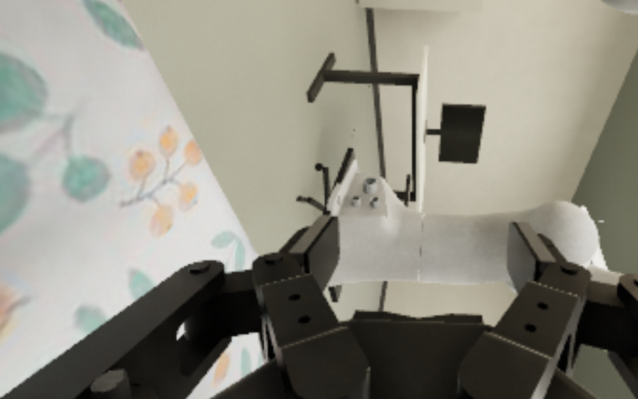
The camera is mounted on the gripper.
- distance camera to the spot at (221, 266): 0.12 m
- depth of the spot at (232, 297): 0.11 m
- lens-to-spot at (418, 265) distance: 0.52 m
